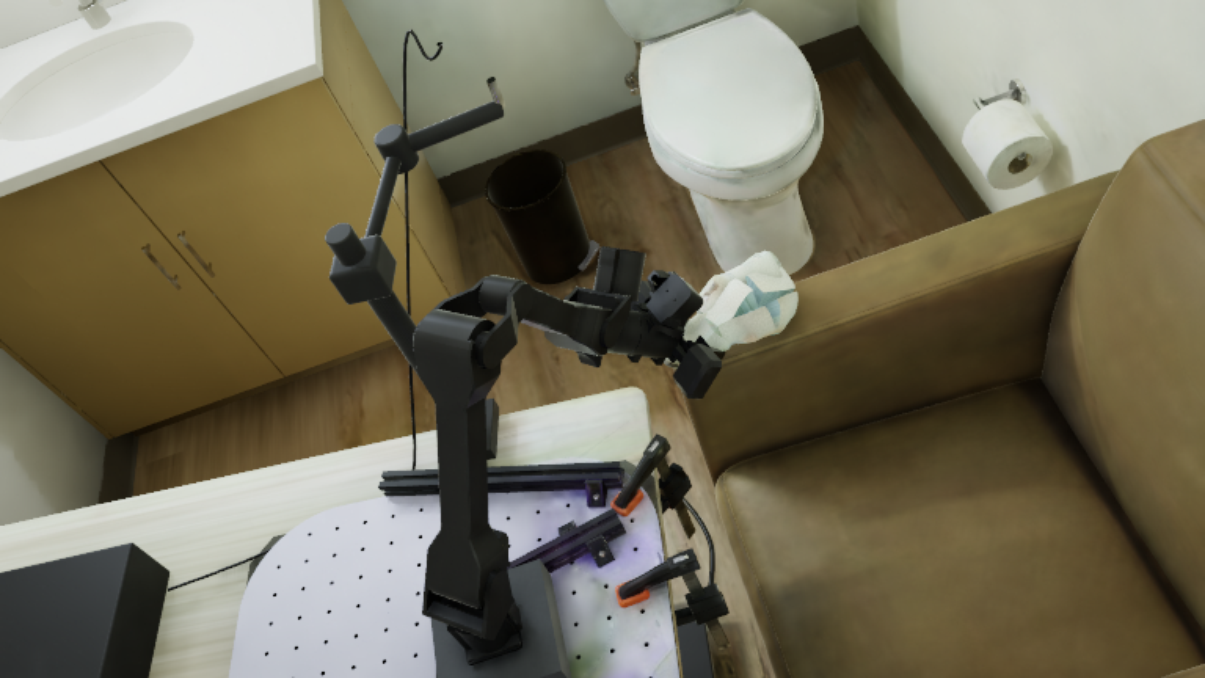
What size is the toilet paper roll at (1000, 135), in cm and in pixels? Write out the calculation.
Real size ≈ 15.5 cm
Edge pixels: (982, 108), (1031, 180)
Size in the image = √((1031 − 982)² + (180 − 108)²) = 87 px
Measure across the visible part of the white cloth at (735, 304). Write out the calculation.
Real size ≈ 10.3 cm
Edge pixels: (719, 274), (755, 341)
Size in the image = √((755 − 719)² + (341 − 274)²) = 76 px
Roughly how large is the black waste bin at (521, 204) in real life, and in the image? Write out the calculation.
Real size ≈ 33.3 cm
Edge pixels: (513, 155), (573, 276)
Size in the image = √((573 − 513)² + (276 − 155)²) = 135 px
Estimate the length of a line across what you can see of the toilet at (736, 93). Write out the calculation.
Real size ≈ 35.1 cm
Edge pixels: (651, 125), (809, 66)
Size in the image = √((809 − 651)² + (125 − 66)²) = 169 px
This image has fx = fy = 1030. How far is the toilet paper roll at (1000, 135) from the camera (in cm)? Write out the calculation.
Distance = focal length × real size / size in the image = 1030 × 15.5 / 87 = 183.5 cm
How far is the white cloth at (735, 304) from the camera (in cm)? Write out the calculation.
Distance = focal length × real size / size in the image = 1030 × 10.3 / 76 = 139.6 cm
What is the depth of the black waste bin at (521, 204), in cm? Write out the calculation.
Distance = focal length × real size / size in the image = 1030 × 33.3 / 135 = 254.1 cm
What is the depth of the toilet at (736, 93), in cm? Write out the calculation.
Distance = focal length × real size / size in the image = 1030 × 35.1 / 169 = 213.9 cm
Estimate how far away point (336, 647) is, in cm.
125.9
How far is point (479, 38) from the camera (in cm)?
254.4
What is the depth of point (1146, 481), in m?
1.320
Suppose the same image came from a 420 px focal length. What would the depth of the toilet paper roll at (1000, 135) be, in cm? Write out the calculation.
Distance = focal length × real size / size in the image = 420 × 15.5 / 87 = 74.8 cm
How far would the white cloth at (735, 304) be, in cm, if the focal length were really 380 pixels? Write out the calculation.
Distance = focal length × real size / size in the image = 380 × 10.3 / 76 = 51.5 cm
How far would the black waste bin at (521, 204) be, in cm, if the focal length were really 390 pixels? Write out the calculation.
Distance = focal length × real size / size in the image = 390 × 33.3 / 135 = 96.2 cm
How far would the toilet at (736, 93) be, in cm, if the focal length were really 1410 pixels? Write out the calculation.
Distance = focal length × real size / size in the image = 1410 × 35.1 / 169 = 292.8 cm
